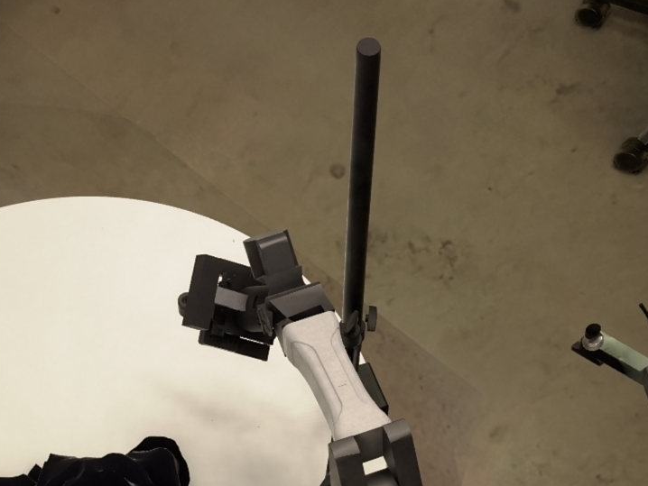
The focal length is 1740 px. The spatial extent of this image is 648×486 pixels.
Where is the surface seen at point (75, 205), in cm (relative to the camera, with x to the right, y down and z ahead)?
(-38.5, -5.9, 268.7)

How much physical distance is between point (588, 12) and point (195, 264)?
1893 mm

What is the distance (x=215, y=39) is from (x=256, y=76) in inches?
5.52

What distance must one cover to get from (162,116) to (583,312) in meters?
0.98

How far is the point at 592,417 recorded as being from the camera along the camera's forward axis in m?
3.29

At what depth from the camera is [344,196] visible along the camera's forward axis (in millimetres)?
3575

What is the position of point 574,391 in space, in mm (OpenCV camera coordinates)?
(477, 283, 3322)

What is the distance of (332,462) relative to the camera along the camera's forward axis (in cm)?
189.4

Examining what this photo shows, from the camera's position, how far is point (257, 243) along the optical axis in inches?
82.15

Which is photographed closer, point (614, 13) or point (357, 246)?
point (357, 246)

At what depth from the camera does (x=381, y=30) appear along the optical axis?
12.568 ft

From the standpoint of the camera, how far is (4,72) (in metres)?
3.75

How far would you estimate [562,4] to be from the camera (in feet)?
12.72

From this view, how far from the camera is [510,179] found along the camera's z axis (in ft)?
11.82

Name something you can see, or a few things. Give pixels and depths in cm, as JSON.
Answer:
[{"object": "black pole", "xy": [360, 142], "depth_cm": 198.6}]

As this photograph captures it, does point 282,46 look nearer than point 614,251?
No

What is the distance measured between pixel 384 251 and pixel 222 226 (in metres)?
0.88

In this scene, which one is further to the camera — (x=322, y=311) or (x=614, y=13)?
(x=614, y=13)
